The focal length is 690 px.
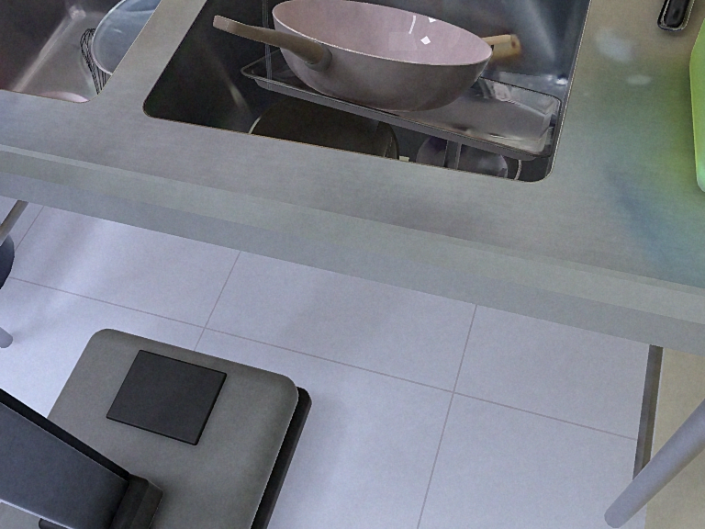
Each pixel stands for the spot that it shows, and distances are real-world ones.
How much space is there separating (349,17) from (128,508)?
34.86 inches

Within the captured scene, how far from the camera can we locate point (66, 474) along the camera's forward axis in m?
1.007

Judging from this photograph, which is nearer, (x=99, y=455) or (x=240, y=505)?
(x=99, y=455)

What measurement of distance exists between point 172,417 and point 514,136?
0.825m

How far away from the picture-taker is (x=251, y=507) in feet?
4.100

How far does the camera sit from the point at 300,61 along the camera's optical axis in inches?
35.34

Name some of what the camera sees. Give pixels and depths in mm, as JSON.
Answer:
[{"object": "frying pan", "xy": [396, 78], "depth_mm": 858}, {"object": "black utensil handle", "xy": [677, 20], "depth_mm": 731}]

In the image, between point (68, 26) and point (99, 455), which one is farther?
point (68, 26)

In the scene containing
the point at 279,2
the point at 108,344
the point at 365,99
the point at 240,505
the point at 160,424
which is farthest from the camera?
the point at 108,344

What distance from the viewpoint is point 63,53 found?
1303 mm

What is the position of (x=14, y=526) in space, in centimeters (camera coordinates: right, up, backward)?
(-61.5, -47.7, -126.0)

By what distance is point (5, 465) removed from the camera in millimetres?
878

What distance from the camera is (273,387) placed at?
1.338 metres

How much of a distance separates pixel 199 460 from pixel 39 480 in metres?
0.366

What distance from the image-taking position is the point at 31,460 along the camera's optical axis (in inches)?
36.45

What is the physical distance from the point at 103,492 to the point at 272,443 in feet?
1.028

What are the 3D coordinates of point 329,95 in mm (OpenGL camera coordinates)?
(-31, 222, -913)

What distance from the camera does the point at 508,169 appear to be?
3.380 feet
